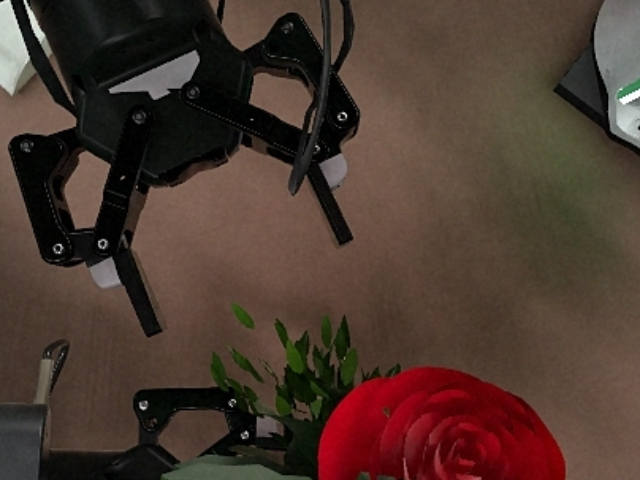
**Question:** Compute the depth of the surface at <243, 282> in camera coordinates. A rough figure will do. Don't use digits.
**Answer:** fifty-six centimetres

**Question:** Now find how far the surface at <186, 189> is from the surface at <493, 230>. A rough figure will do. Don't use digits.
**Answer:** twenty-four centimetres

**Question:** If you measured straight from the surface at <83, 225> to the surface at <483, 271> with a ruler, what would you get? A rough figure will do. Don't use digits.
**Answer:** thirty-one centimetres

